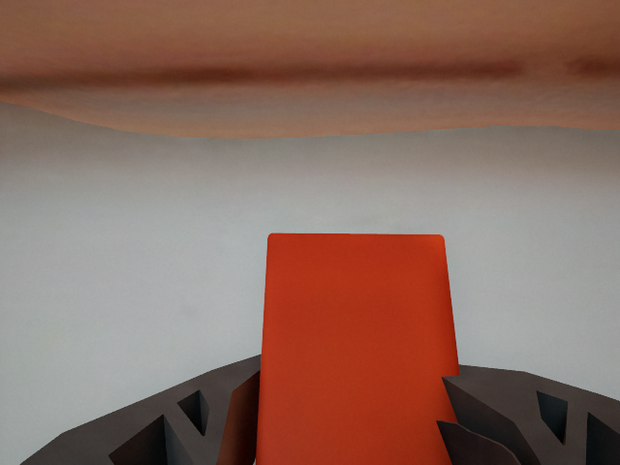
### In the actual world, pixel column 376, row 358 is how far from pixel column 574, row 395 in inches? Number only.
1.0

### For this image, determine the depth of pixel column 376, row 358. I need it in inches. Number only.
3.7

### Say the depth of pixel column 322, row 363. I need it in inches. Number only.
3.7

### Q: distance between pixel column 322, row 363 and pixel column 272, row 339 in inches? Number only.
0.3

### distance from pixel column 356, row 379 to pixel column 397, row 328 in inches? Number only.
0.4

